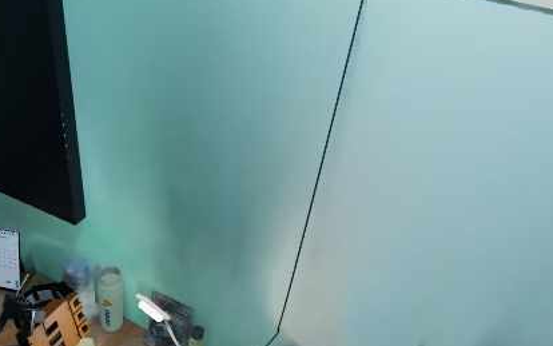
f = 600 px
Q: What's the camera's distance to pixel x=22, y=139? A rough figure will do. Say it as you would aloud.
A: one hundred forty-eight centimetres
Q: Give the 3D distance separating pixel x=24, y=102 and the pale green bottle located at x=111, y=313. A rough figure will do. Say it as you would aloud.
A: sixty-three centimetres
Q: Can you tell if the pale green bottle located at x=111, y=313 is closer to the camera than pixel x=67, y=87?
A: no
